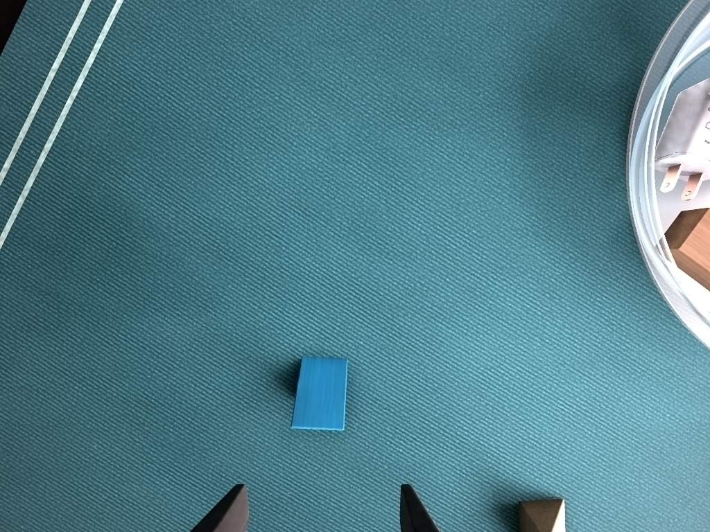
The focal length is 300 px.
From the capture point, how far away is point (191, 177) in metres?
0.176

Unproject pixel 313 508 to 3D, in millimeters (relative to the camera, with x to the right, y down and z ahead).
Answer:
(-26, 148, 184)

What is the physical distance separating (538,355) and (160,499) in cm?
24.4

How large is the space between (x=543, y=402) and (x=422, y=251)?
0.118m

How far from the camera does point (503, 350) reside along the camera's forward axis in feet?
0.597

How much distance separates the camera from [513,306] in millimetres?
181

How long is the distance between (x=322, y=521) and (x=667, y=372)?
0.748ft

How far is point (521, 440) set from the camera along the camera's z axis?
0.184 m

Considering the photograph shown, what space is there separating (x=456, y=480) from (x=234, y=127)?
0.818 feet

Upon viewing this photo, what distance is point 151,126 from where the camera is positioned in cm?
17.5

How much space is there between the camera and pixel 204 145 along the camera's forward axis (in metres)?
0.176

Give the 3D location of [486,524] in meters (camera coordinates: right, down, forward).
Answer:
(0.081, 0.159, 0.186)

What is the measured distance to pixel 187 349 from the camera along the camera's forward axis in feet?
0.591

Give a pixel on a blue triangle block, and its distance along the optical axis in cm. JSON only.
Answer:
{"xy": [327, 383], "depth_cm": 17.1}

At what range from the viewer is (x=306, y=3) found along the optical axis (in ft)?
0.569
